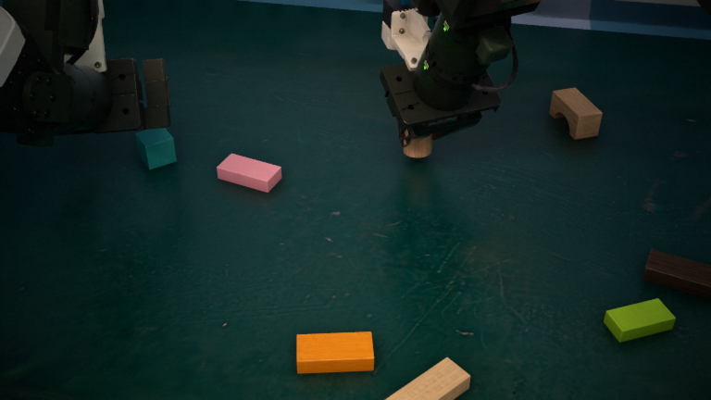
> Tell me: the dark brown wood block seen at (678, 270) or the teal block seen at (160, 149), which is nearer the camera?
The dark brown wood block is closer.
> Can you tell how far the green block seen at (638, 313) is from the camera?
It's 0.66m away.
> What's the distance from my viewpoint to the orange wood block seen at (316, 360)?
Somewhere near 0.62m.
